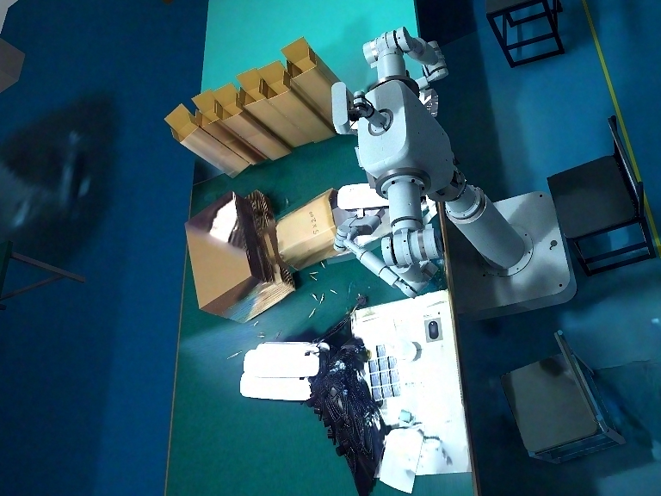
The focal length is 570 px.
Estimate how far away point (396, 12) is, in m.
2.909
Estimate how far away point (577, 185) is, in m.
2.372
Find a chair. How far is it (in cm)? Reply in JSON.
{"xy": [550, 384], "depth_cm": 215.3}
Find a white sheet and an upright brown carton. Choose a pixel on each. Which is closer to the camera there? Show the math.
White sheet: pixel (401, 441), depth ≈ 206.0 cm
Upright brown carton: pixel (280, 89), depth ≈ 263.7 cm
Depths: 206.0 < 263.7
Closer to the camera: white sheet
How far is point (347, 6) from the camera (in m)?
3.133
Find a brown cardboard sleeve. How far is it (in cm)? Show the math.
Pixel: (302, 250)
Opposite edges: (301, 205), (324, 259)
Apparent size = √((324 − 301)² + (259 − 205)²) = 59 px
Real size ≈ 26.0 cm
Depth = focal length × real size / apparent size = 570 × 26.0 / 59 = 251.2 cm
